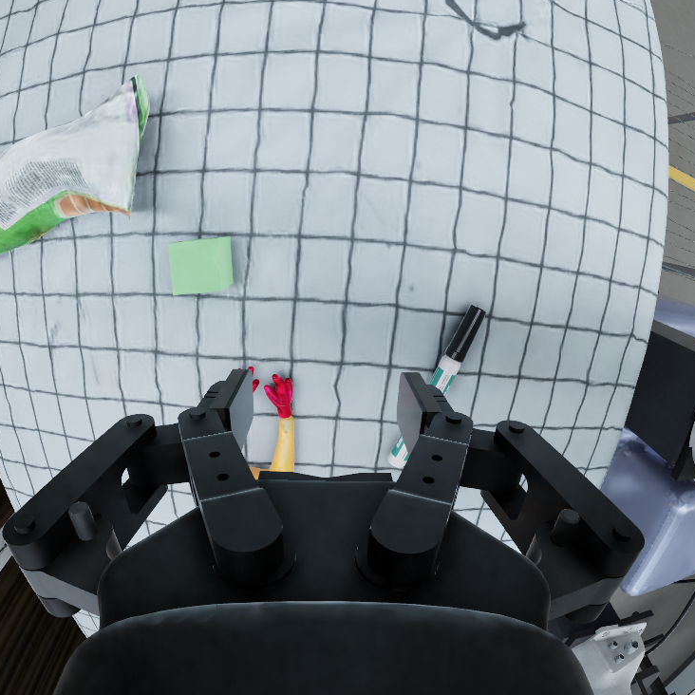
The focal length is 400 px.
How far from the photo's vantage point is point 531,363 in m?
0.319

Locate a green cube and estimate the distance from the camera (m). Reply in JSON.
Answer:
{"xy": [193, 258], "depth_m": 0.245}

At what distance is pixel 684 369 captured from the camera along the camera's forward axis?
1.218 ft

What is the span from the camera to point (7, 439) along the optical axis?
0.319 meters

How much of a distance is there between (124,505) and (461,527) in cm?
8.2

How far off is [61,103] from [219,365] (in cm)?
26.9

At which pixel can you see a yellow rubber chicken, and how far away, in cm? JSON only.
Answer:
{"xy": [282, 391], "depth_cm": 30.4}

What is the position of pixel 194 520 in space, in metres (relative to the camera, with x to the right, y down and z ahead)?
(-0.030, 0.034, 0.069)

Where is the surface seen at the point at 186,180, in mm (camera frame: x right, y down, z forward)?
(-117, -125, 263)

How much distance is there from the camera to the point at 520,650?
1.01 inches

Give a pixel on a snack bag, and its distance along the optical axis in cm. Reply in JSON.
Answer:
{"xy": [92, 174], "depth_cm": 20.7}

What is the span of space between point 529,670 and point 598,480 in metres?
0.446

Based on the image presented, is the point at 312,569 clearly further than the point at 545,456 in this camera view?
No

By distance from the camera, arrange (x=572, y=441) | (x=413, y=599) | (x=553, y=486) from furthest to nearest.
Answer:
(x=572, y=441) → (x=553, y=486) → (x=413, y=599)

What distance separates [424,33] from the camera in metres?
0.235

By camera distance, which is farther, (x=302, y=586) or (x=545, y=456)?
(x=545, y=456)

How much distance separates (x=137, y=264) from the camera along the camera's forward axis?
0.913ft

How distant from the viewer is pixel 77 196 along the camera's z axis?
230mm

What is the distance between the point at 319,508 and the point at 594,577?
0.061 m

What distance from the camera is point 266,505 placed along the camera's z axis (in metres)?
0.064
